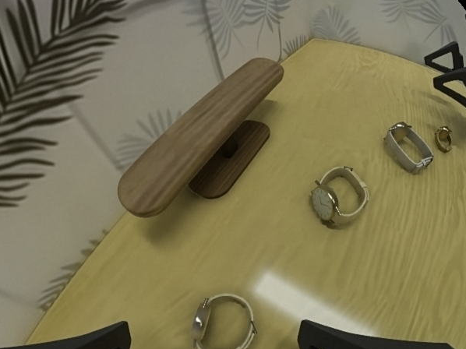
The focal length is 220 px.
### The gripper tips — how far from the cream band watch at (324,199)?
14.0 cm

### move needed by the fingertips to reach pixel (383,184), gripper frame
right 18.1 cm, up 7.7 cm, forward 9.6 cm

### Would the gripper still be short of the white strap watch at (399,134) after advancing 20 cm in the direction it points? Reply YES or NO.
NO

### Given the gripper's current pointing direction, how far ahead of the fingertips is the light strap watch at (195,336)?
4.0 cm

### how far forward must the claw go to be level with the brown wooden watch stand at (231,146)
16.0 cm

